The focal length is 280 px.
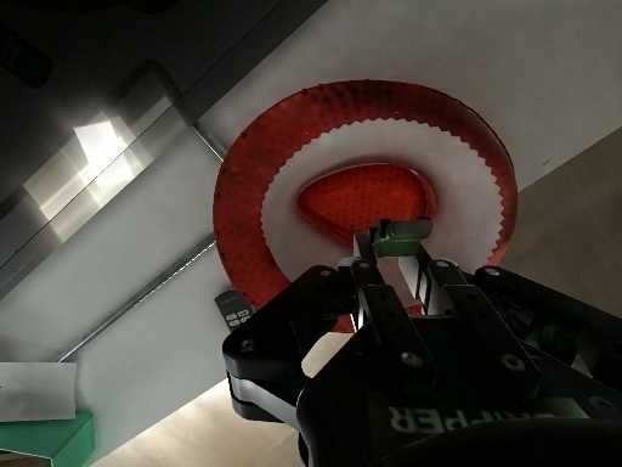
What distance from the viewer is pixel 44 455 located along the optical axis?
0.354 meters

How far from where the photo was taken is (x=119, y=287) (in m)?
0.361

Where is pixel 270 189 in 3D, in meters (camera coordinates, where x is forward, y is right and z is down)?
(0.225, -0.033, -0.036)

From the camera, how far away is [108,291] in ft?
1.191

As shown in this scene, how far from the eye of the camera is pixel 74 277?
360mm

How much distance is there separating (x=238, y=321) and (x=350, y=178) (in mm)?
217

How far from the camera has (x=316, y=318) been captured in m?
0.127

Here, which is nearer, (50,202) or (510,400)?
(510,400)

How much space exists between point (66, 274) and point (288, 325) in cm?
40.9

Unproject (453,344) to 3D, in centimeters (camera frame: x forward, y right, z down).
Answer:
(8.4, 4.3, 3.3)

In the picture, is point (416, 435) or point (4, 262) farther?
point (4, 262)

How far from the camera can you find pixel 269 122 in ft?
0.661

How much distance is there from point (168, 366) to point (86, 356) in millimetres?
116

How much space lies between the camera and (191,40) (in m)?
0.170

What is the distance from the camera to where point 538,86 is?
278mm

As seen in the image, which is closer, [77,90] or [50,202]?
[77,90]
